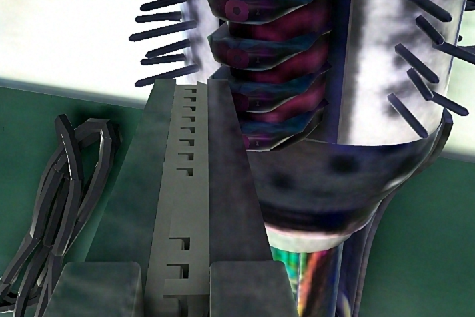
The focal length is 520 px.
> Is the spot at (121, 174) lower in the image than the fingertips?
Yes
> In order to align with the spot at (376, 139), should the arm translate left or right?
Right
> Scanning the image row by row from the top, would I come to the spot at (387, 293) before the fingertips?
No
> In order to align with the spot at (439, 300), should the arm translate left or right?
Right
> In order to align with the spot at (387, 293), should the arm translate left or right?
Right
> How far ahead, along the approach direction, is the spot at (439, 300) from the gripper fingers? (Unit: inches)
2.4 inches
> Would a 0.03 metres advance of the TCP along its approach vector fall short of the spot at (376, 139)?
No
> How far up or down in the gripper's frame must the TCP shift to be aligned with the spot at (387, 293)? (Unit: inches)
4.1 inches down
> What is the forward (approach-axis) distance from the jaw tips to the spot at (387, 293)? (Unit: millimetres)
70 millimetres
